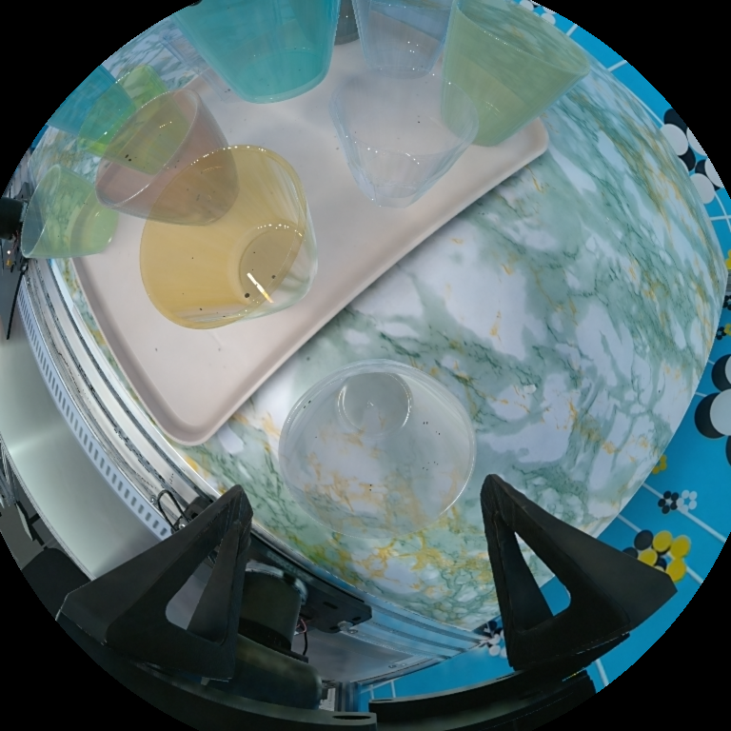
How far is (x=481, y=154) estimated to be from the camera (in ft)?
0.469

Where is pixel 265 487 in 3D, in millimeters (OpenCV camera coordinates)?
(-75, 91, 183)

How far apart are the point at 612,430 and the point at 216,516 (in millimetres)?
292

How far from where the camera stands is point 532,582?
0.209 ft

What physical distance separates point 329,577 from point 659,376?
37.9 cm

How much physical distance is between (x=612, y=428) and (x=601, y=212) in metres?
0.190

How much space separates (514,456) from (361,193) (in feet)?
0.690

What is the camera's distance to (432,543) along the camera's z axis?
0.623ft

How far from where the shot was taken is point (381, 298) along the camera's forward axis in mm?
163

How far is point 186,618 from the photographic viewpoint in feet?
0.741

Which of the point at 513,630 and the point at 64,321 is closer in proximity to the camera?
the point at 513,630

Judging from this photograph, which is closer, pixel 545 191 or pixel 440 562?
pixel 545 191

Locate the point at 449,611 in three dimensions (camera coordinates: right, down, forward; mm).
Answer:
(92, 270, 208)

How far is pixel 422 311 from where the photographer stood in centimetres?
16.4

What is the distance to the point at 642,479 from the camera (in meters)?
0.186

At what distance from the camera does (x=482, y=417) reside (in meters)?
0.173
